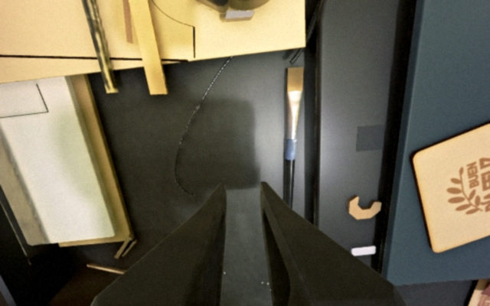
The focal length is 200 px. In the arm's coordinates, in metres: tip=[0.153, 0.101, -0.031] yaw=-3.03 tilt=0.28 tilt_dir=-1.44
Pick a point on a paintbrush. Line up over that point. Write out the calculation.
Paintbrush: pixel (298, 79)
Where the gripper would land: (242, 162)
Offset right in the picture ≈ 0.040 m
Offset up in the picture ≈ 0.063 m
Picture right, in the arm's axes = (cos(yaw), sin(yaw)) = (cos(-3.03), sin(-3.03)) = (-0.994, -0.111)
Picture up, in the arm's axes = (-sin(yaw), cos(yaw)) = (0.111, -0.994)
Move = offset right × picture right + offset up × picture up = 0.040 × (-0.994, -0.111) + 0.063 × (0.111, -0.994) = (-0.033, -0.067) m
New position = tip + move = (0.153, 0.101) + (-0.033, -0.067) = (0.120, 0.034) m
Distance to move = √((-0.033)² + (-0.067)²) = 0.075 m
Lined up already (within 0.02 m)? 0.075 ≥ 0.02, so no
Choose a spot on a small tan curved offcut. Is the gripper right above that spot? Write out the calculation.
Small tan curved offcut: pixel (368, 211)
Where the gripper would land: (242, 162)
Offset right in the picture ≈ 0.096 m
Offset up in the picture ≈ -0.035 m
Picture right, in the arm's axes = (cos(yaw), sin(yaw)) = (cos(-3.03), sin(-3.03)) = (-0.994, -0.111)
Picture up, in the arm's axes = (-sin(yaw), cos(yaw)) = (0.111, -0.994)
Move = offset right × picture right + offset up × picture up = 0.096 × (-0.994, -0.111) + (-0.035) × (0.111, -0.994) = (-0.099, 0.024) m
New position = tip + move = (0.153, 0.101) + (-0.099, 0.024) = (0.054, 0.125) m
Distance to move = √((-0.099)² + 0.024²) = 0.102 m
Lined up (within 0.02 m)? 0.102 ≥ 0.02, so no
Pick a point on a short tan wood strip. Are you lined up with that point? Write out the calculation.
Short tan wood strip: pixel (153, 65)
Where the gripper would land: (242, 162)
Offset right in the picture ≈ -0.054 m
Offset up in the picture ≈ 0.072 m
Picture right, in the arm's axes = (cos(yaw), sin(yaw)) = (cos(-3.03), sin(-3.03)) = (-0.994, -0.111)
Picture up, in the arm's axes = (-sin(yaw), cos(yaw)) = (0.111, -0.994)
Move = offset right × picture right + offset up × picture up = -0.054 × (-0.994, -0.111) + 0.072 × (0.111, -0.994) = (0.062, -0.066) m
New position = tip + move = (0.153, 0.101) + (0.062, -0.066) = (0.215, 0.035) m
Distance to move = √(0.062² + (-0.066)²) = 0.091 m
Lined up (within 0.02 m)? 0.091 ≥ 0.02, so no
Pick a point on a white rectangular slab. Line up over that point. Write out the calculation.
White rectangular slab: pixel (63, 180)
Where the gripper would land: (242, 162)
Offset right in the picture ≈ -0.137 m
Offset up in the picture ≈ -0.007 m
Picture right, in the arm's axes = (cos(yaw), sin(yaw)) = (cos(-3.03), sin(-3.03)) = (-0.994, -0.111)
Picture up, in the arm's axes = (-sin(yaw), cos(yaw)) = (0.111, -0.994)
Move = offset right × picture right + offset up × picture up = -0.137 × (-0.994, -0.111) + (-0.007) × (0.111, -0.994) = (0.135, 0.022) m
New position = tip + move = (0.153, 0.101) + (0.135, 0.022) = (0.288, 0.123) m
Distance to move = √(0.135² + 0.022²) = 0.137 m
Lined up already (within 0.02 m)? 0.137 ≥ 0.02, so no
